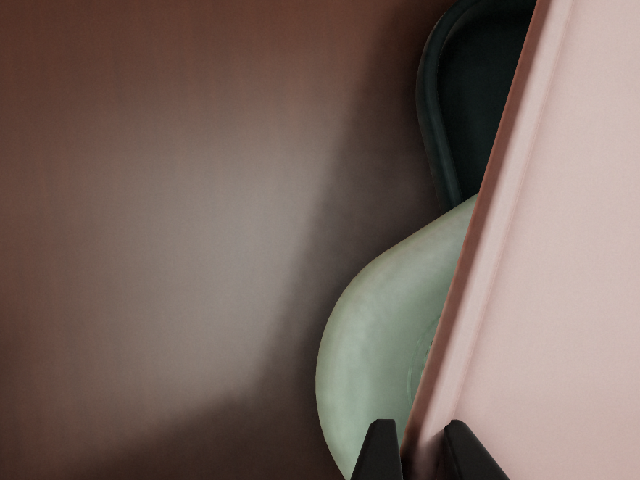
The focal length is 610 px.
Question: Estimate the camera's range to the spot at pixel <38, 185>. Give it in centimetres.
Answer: It's about 14.3 cm away.

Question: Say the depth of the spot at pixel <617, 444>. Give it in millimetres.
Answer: The spot at pixel <617, 444> sits about 102 mm away.

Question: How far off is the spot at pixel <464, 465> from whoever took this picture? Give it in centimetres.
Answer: I'd say 7.1 cm.

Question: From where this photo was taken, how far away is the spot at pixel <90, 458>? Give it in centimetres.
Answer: Around 14.0 cm.

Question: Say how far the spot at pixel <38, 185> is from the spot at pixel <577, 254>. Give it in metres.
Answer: Around 0.117 m.

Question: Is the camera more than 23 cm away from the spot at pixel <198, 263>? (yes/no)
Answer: no

